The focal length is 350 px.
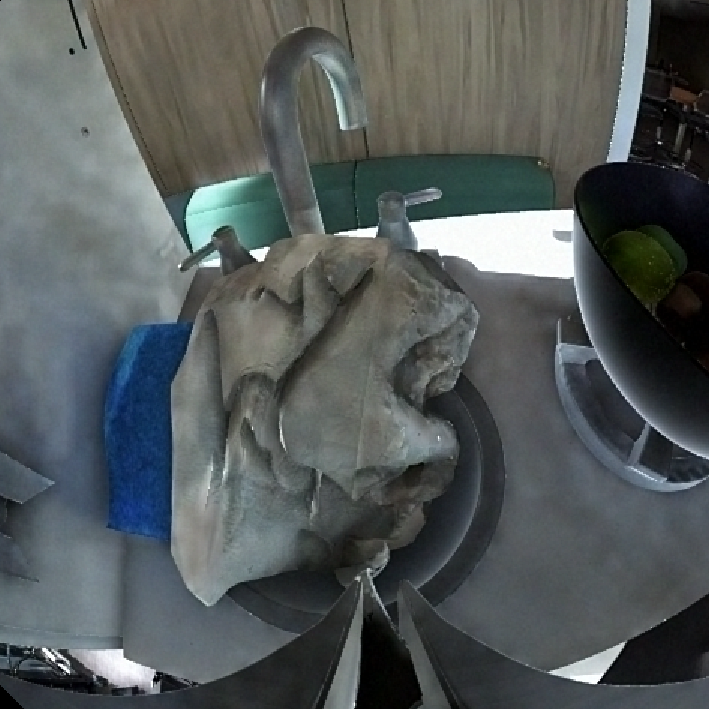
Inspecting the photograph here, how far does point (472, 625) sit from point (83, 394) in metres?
0.21

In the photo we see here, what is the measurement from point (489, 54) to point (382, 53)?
1.220ft

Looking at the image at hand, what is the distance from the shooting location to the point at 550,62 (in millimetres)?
776

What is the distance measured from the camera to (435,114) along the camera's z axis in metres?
1.05

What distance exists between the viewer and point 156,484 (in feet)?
0.46

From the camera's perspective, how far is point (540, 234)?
0.24 meters

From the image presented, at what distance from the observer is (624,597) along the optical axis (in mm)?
93

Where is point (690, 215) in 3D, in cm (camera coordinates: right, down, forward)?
(20.3, -8.4, 12.9)

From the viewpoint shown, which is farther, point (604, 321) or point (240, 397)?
point (240, 397)

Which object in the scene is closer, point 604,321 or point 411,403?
point 604,321

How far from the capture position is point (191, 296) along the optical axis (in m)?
0.26

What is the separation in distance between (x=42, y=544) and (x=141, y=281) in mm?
173

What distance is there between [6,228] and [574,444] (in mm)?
286

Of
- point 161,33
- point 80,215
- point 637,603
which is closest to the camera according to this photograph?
point 637,603

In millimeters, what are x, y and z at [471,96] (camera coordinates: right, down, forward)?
(408, -929, 968)

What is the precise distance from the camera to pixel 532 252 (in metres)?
0.23

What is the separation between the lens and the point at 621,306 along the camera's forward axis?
3.26 inches
